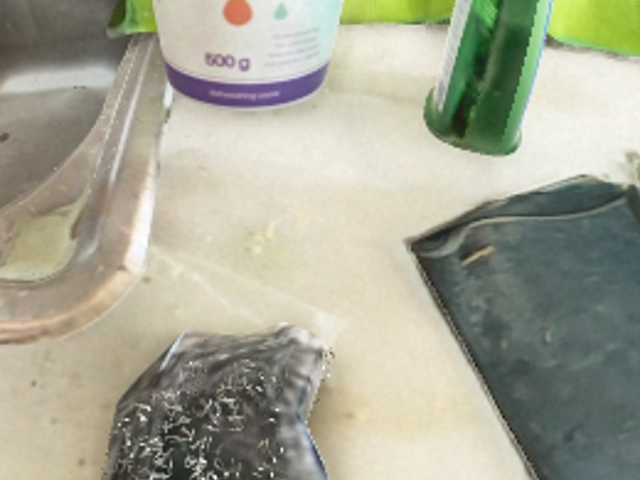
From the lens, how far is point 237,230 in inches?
7.77

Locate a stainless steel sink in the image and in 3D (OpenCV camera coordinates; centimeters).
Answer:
(65, 222), at (-10.6, -0.6, 19.5)

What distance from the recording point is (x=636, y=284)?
0.18 m

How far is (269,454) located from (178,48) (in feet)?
0.65

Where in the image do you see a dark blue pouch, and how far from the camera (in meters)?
(572,291), 0.177 meters

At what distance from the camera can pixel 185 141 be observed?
0.773ft

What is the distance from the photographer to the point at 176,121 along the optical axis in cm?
24.7

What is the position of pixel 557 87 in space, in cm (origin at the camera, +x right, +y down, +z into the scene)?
(16.5, -9.9, 31.6)

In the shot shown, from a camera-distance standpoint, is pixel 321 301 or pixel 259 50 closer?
pixel 321 301

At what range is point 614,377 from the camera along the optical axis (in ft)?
0.52

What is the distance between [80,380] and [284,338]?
0.215 feet

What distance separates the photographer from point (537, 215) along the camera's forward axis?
212 mm

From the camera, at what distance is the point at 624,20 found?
379 mm

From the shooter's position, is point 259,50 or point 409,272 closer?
point 409,272

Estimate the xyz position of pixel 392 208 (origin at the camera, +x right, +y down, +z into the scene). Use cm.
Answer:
(3.1, -1.3, 21.5)

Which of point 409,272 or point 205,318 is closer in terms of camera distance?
point 205,318

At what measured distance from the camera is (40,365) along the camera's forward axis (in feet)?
0.48

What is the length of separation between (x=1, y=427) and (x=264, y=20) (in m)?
0.20

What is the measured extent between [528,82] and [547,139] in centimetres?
5.8
